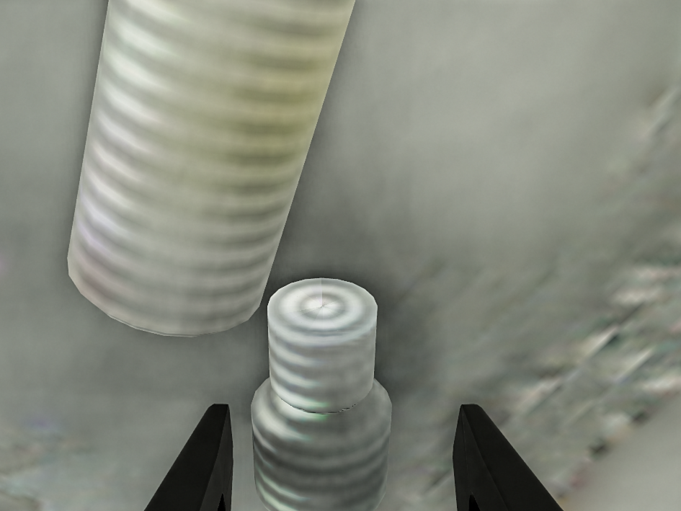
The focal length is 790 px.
**Give me the depth of the point at x=379, y=287. (in cm) Just the number.**
13.7

**how far sideways is the point at x=654, y=46 from the tool tip
(in cm)**
4.5 to the right

**Robot, how far are your fingertips from the point at x=563, y=16, in cm? Just the number.**
7.6

**How far left/right must the TCP travel to sit in line with the point at x=379, y=287, in cm?**
0.6 to the right

**What's the depth of the point at x=654, y=46 in this frame, in cm? Just the number.**
11.6

